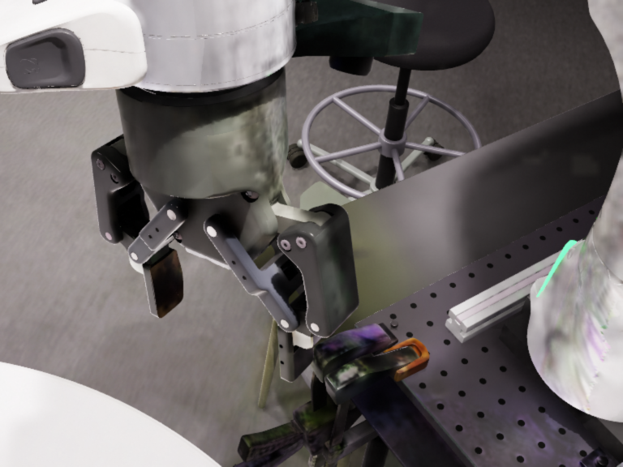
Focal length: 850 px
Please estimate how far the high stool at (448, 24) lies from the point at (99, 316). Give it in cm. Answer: Looks like 109.8 cm.
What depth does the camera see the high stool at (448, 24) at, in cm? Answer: It's 184.3 cm away.
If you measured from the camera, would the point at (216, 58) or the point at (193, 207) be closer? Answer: Should be the point at (216, 58).
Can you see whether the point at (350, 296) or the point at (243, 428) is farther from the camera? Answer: The point at (243, 428) is more distant.
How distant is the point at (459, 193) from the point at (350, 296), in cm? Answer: They're about 58.8 cm apart.
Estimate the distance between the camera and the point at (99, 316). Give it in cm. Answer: Estimated at 212.6 cm.
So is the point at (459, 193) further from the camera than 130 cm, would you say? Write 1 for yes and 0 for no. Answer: 0
